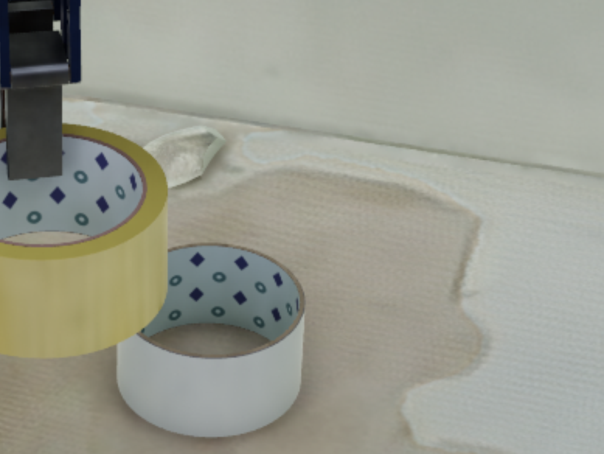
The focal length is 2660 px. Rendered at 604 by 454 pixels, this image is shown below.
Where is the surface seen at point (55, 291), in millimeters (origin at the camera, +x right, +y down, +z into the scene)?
(-94, 24, 1007)

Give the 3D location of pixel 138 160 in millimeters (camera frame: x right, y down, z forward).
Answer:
(-65, -26, 1055)

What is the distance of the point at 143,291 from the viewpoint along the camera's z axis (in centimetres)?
103.3

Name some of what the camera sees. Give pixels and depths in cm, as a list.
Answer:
- white tape core (205, 271): 118.6 cm

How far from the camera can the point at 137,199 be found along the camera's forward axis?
41.61 inches

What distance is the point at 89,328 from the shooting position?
3.353 ft

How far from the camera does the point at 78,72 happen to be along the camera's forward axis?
101.5 centimetres

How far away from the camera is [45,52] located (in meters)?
1.021

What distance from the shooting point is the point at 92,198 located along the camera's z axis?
108.1 cm

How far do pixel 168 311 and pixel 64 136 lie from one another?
0.150 metres

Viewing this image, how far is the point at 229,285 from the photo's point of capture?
1.190 metres

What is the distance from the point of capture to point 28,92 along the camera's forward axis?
3.413 ft
